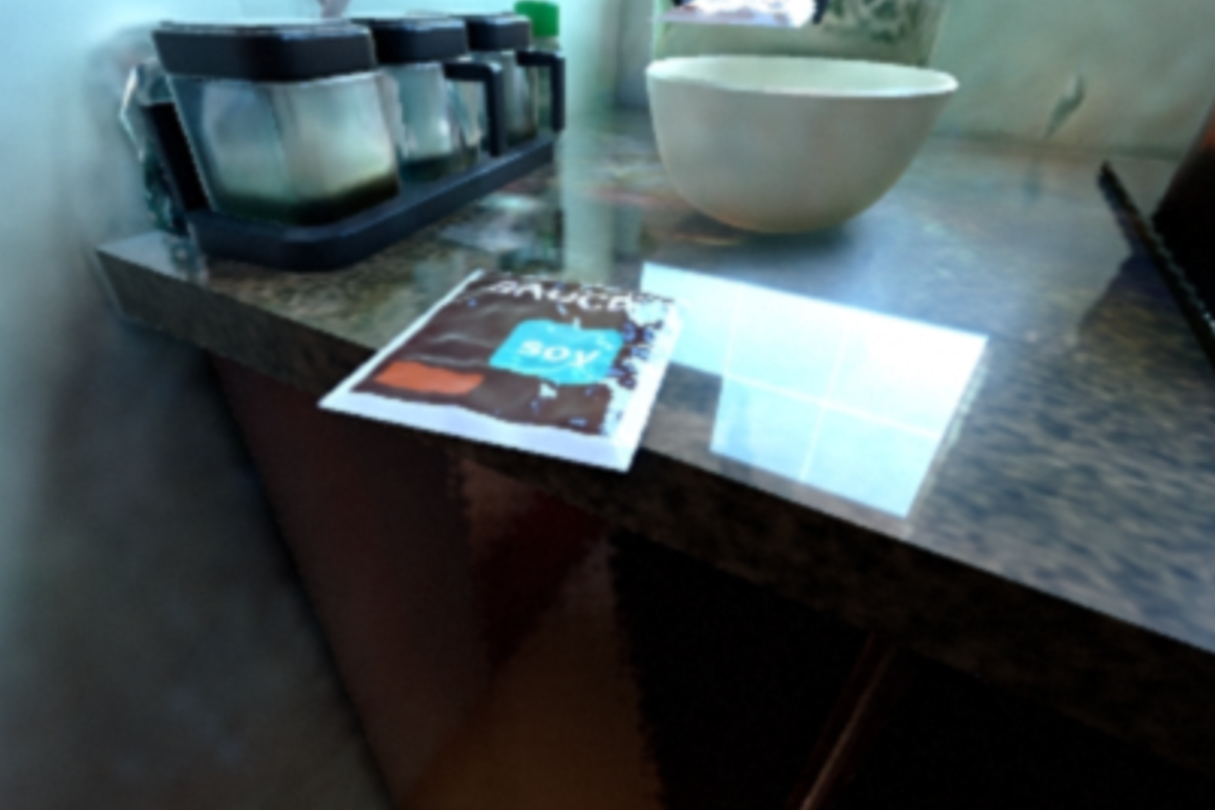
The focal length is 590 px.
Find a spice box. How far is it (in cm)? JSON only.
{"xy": [261, 152], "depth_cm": 26.5}
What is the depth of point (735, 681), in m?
0.262
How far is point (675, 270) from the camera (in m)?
0.292
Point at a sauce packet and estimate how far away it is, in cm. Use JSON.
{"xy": [506, 346], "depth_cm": 21.7}
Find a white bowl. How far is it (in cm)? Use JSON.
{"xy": [757, 116], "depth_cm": 27.0}
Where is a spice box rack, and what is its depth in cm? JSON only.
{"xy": [234, 234], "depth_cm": 27.8}
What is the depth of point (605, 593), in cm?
27.9
